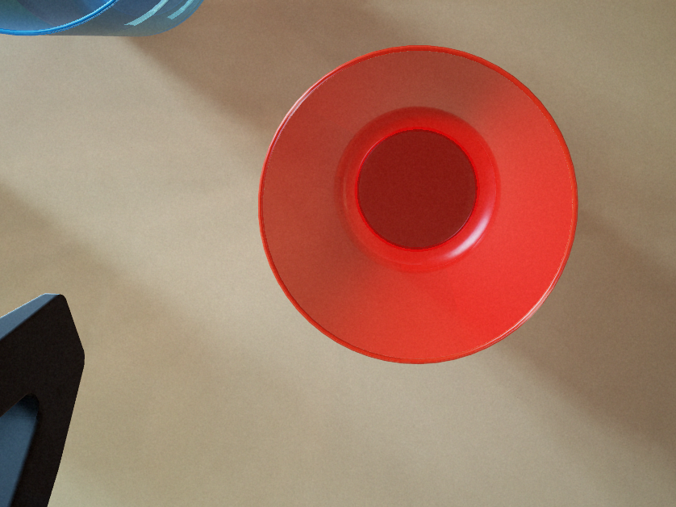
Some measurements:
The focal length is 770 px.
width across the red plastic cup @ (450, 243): 8.0 centimetres
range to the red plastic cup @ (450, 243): 26.9 centimetres
